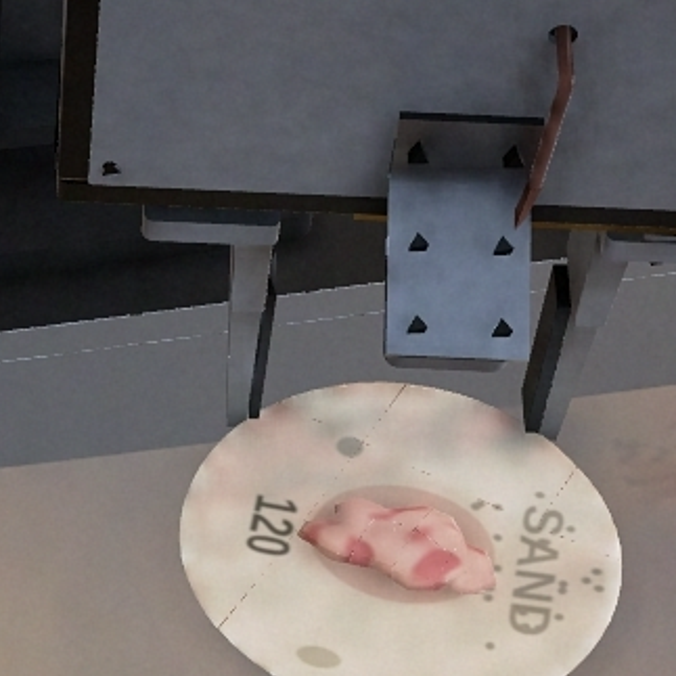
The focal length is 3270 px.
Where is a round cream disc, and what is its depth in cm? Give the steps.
Location: (480, 639)
Endpoints: (179, 551), (621, 551)
Size in the image = 621 − 179 = 442 px
Real size ≈ 9.4 cm
Depth = focal length × real size ÷ size in the image = 3270 × 9.4 ÷ 442 = 69.5 cm
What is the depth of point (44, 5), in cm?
140.0
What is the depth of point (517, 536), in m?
0.695
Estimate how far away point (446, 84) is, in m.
0.602
